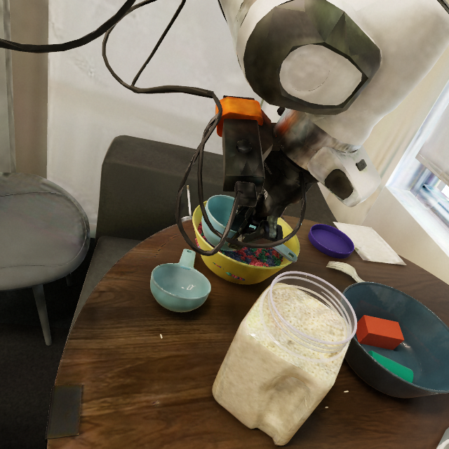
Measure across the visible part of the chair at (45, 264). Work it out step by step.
True size ~ 72.5 cm
Edges: (45, 178), (45, 341)
Size in the image = 341 - 178 = 163 px
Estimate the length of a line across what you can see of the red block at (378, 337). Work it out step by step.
True size ~ 4.1 cm
Edges: (377, 347), (382, 319)
Size in the image = sqrt((382 - 377)**2 + (347 - 319)**2) = 28 px
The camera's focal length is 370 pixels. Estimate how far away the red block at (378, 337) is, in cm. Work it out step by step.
Distance = focal length * true size / size in the image = 370 * 4.1 / 28 = 54.2 cm
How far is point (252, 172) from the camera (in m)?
0.340
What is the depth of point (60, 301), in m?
1.748
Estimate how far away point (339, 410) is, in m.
0.442
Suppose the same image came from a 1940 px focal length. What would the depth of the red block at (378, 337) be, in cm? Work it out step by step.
Distance = focal length * true size / size in the image = 1940 * 4.1 / 28 = 284.1 cm
